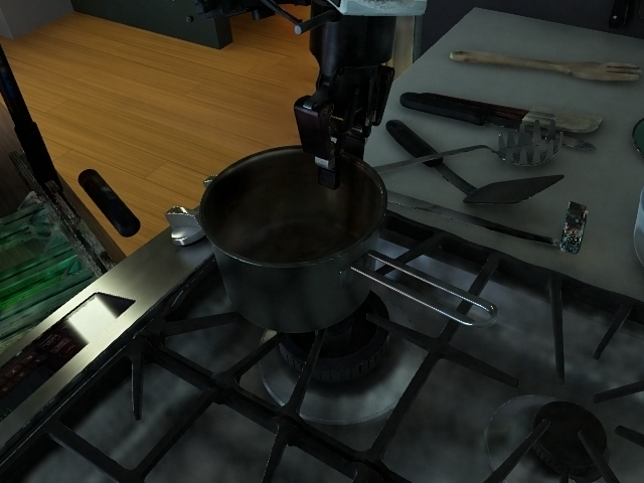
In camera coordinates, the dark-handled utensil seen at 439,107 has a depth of 89 cm.
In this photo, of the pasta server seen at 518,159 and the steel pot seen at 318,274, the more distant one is the pasta server.
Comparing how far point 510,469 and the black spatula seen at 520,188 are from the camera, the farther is the black spatula seen at 520,188.
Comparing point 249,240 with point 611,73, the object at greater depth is point 611,73.
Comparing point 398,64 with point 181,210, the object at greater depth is point 398,64.
